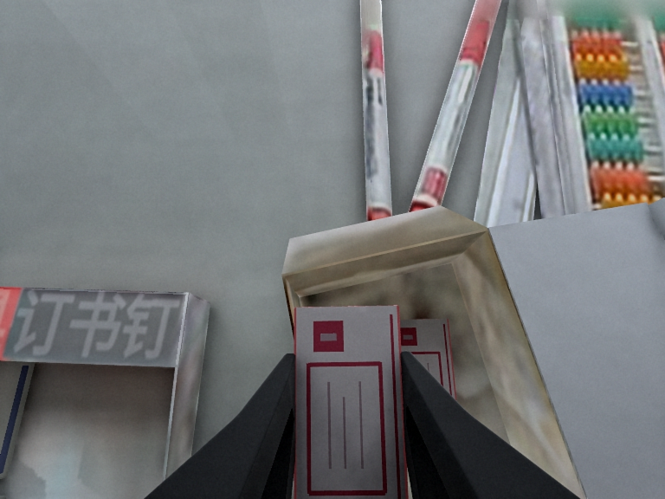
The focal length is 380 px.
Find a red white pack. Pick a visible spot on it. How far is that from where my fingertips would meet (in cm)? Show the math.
Where the fingertips would meet: at (347, 368), depth: about 11.0 cm
Red white pack: at (343, 428), depth: about 10.1 cm
Forward = object depth - fingertip depth = 10.1 - 11.0 = -0.9 cm
Right of the fingertips: about -0.2 cm
Down from the fingertips: about 1.3 cm
Distance = sqrt(forward^2 + right^2 + down^2) = sqrt((-0.9)^2 + (-0.2)^2 + 1.3^2) = 1.6 cm
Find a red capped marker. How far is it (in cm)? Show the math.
Position in the image: (453, 112)
Opposite edges: (453, 67), (479, 75)
Apparent size = sqrt((479 - 453)^2 + (75 - 67)^2) = 27 px
Actual size: about 1.6 cm
Distance from the camera = focal length * actual size / apparent size = 380 * 1.6 / 27 = 22.5 cm
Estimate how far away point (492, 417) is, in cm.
18.1
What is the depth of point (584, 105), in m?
0.208
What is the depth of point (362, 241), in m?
0.153
